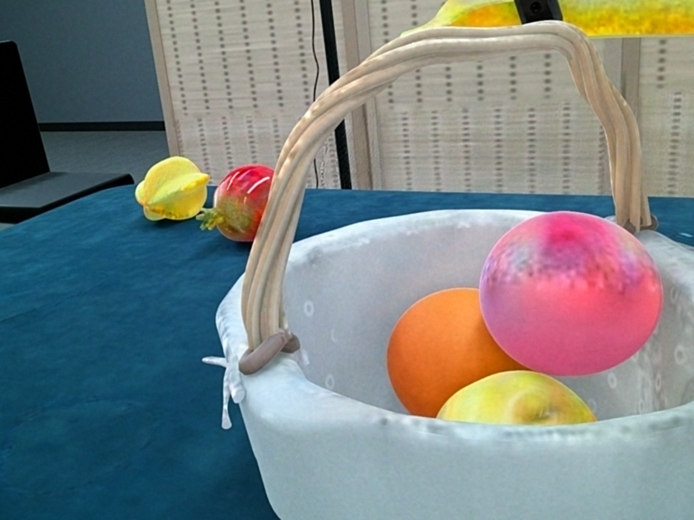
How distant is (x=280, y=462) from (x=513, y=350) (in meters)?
0.112

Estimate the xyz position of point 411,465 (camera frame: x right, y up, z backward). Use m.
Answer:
(0.020, -0.063, -0.217)

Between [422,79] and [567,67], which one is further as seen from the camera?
[422,79]

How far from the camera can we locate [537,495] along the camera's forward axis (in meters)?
0.206

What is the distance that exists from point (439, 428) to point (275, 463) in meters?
0.063

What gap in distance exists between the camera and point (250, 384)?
0.250 metres

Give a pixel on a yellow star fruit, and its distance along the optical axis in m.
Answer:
(173, 184), 0.802 m

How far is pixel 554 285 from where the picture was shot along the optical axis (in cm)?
27.2

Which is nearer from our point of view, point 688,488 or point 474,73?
point 688,488

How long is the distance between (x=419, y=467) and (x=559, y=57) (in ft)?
3.649

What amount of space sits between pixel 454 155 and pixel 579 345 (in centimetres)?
110.2

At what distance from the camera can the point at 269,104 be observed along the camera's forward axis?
4.841ft

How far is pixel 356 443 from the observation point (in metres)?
0.222

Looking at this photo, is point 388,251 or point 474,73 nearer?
point 388,251

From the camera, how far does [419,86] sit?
1.329m

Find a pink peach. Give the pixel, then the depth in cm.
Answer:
[545, 290], 27.3 cm

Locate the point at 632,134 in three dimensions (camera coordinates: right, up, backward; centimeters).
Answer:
(12.7, 5.6, -31.4)

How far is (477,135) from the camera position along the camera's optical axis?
1.311 metres

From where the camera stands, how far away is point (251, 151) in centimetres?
153.4
